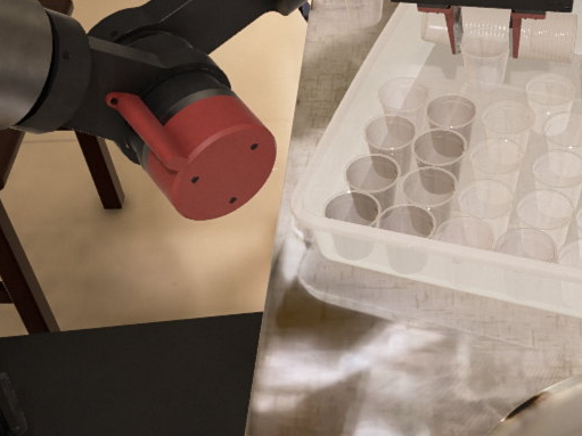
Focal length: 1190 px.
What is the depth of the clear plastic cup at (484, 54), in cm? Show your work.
Real span: about 5.5 cm
Endpoints: (484, 26), (484, 91)
Span in pixels = 91 - 26 = 65 px
Depth = focal length * real span / span in pixels = 1190 * 5.5 / 65 = 100.7 cm
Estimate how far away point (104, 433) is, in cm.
141.0
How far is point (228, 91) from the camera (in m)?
0.618
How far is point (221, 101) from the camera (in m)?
0.604
